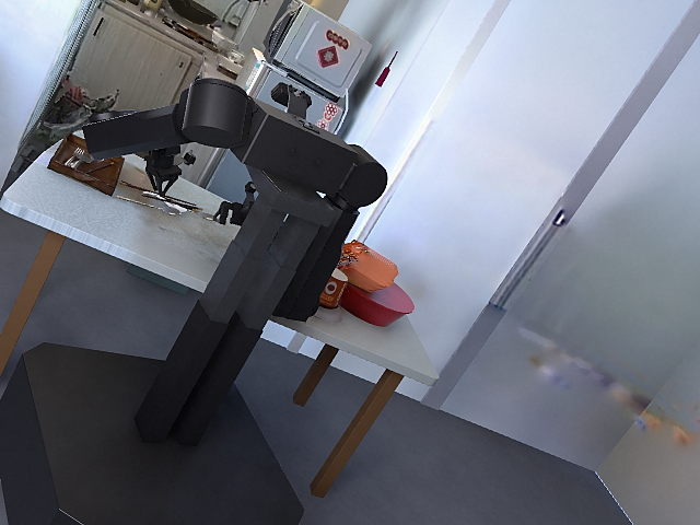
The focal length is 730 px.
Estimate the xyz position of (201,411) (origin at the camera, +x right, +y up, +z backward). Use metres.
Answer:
(-0.349, -0.351, -1.710)

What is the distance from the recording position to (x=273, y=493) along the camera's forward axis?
1760 mm

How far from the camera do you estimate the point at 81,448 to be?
1.549 meters

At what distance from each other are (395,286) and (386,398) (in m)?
0.400

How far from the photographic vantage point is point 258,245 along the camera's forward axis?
1.535 metres

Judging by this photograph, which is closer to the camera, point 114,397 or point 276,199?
point 276,199

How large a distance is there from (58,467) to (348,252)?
107.3 cm

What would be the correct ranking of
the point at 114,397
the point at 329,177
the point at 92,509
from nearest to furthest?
1. the point at 92,509
2. the point at 329,177
3. the point at 114,397

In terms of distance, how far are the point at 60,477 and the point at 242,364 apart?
1.471ft

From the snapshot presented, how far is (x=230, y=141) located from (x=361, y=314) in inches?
33.70

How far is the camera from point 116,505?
4.795 feet

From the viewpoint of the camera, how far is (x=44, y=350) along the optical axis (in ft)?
5.830

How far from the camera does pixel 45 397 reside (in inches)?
64.21

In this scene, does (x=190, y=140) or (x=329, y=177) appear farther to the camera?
(x=329, y=177)

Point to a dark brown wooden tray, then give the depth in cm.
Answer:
[93, 179], 198.3 cm

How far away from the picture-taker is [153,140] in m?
1.559

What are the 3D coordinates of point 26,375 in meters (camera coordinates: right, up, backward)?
(-0.741, -0.260, -1.667)

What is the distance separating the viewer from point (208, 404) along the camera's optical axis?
1.707 meters
